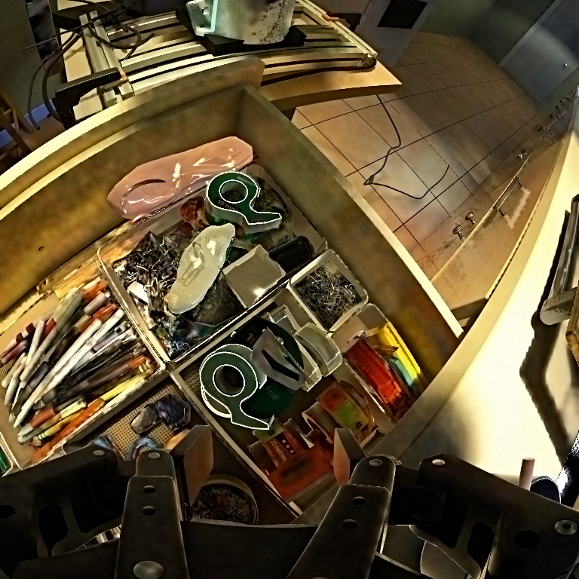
* **the tape packaging located at (347, 408) lateral offset from jaws (millimetres; count right as positive):** 66
* **TCP proximity winner point (422, 555) vs point (407, 360):** point (422, 555)
* **L/R offset from the gripper to point (142, 362) (millimetres; count right as positive):** -143
* **the tape packaging located at (347, 408) offset from the fingertips along pointing direction (millimetres):** 162
* **point (142, 362) offset from the fingertips along pointing direction (millimetres):** 152
